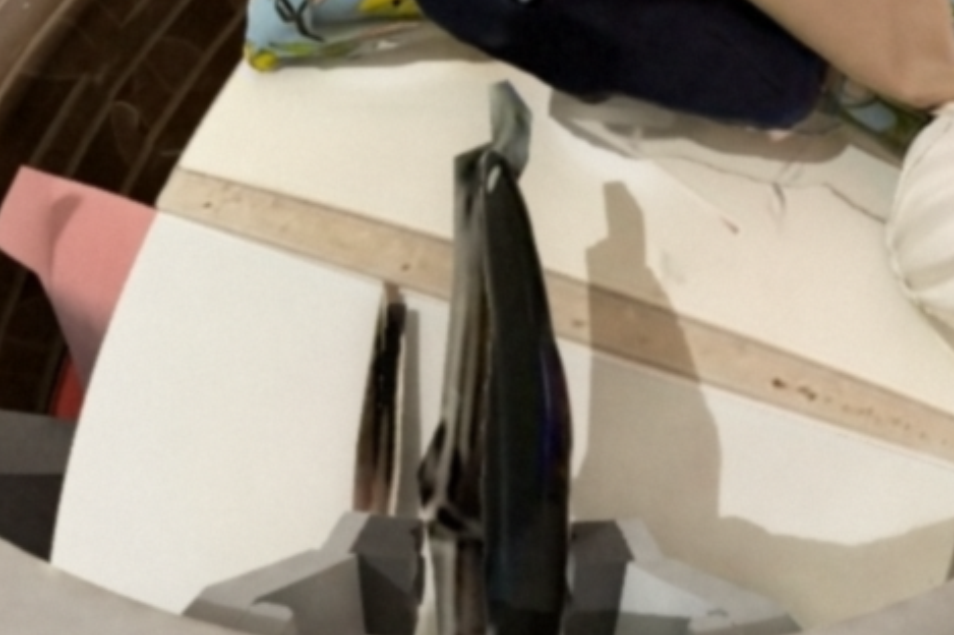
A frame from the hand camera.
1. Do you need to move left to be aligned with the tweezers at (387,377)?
Yes
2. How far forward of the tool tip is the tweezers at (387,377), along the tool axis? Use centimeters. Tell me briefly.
4.1 cm forward.
